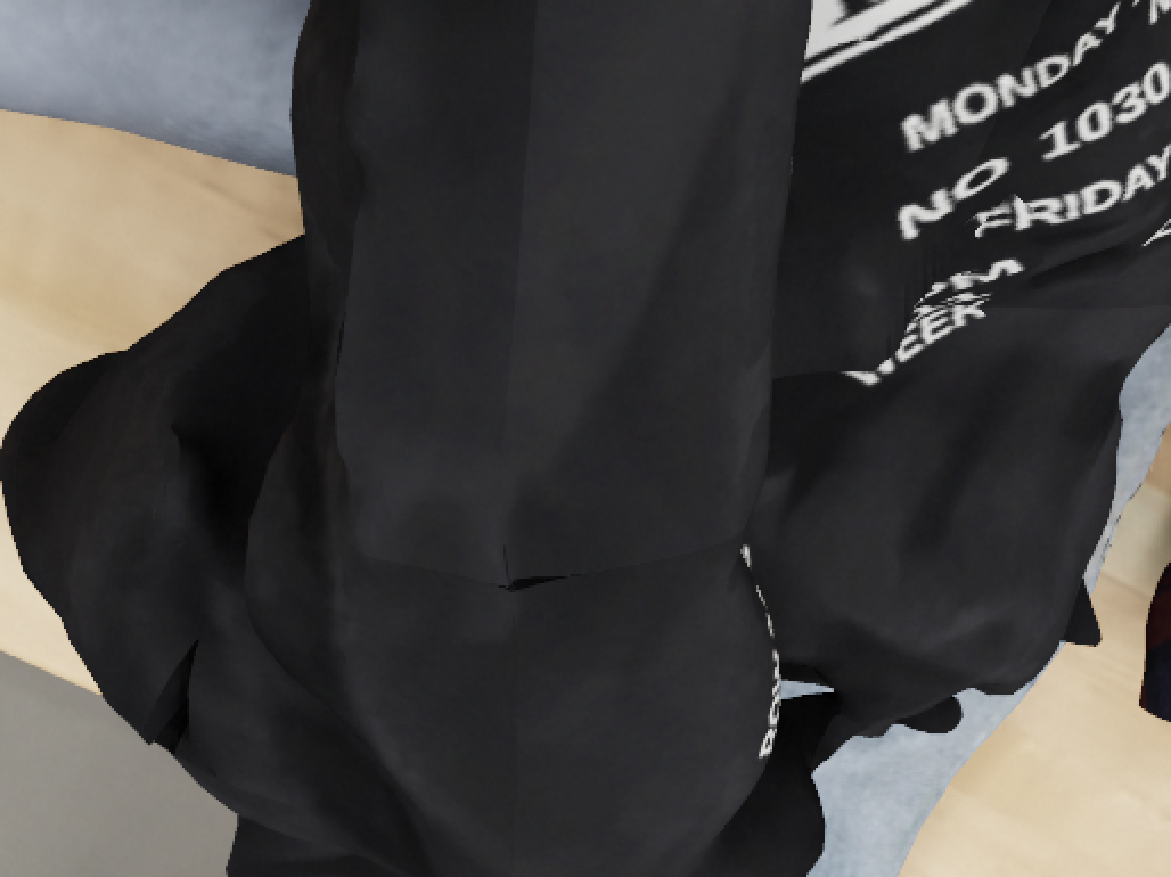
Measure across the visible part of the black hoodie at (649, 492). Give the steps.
Actual size ≈ 20.3 cm
Opposite edges: (2, 492), (1113, 492)
Apparent size = 1113 − 2 = 1111 px
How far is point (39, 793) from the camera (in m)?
1.788
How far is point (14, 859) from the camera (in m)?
1.836
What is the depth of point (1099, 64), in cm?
24.9
